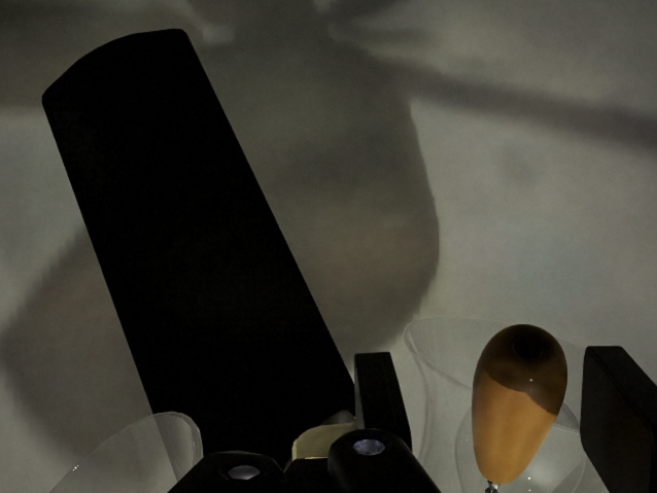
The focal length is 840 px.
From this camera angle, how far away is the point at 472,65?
49.85 inches

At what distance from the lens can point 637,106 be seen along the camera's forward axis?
118.9cm

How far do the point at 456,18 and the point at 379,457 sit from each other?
1317mm

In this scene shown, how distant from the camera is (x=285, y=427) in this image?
52.5 cm

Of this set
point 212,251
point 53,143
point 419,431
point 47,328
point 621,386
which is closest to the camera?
point 621,386

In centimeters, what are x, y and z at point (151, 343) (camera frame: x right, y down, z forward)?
(-12.4, 6.8, 58.4)

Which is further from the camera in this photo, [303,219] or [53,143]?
[53,143]

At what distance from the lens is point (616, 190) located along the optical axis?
1071mm

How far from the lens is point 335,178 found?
1.097m

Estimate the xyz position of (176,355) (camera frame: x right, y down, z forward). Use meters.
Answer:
(-0.105, 0.075, 0.573)

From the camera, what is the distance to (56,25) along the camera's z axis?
1.370 meters

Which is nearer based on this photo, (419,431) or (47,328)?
(419,431)

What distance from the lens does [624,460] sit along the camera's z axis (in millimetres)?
143

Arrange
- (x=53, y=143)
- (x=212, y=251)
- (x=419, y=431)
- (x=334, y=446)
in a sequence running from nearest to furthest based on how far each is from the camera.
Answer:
(x=334, y=446) → (x=212, y=251) → (x=419, y=431) → (x=53, y=143)

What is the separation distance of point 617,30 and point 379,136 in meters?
0.454

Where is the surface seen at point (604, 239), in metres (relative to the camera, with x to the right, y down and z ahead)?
(0.331, -0.008, 1.013)

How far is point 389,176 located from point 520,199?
0.554 feet

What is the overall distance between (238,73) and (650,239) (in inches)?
24.87

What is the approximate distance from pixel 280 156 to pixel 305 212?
0.374 feet

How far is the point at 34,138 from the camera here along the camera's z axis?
116.7 centimetres

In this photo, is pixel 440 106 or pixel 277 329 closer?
pixel 277 329

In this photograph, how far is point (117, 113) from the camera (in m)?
0.729

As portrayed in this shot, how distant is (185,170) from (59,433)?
1.117 ft
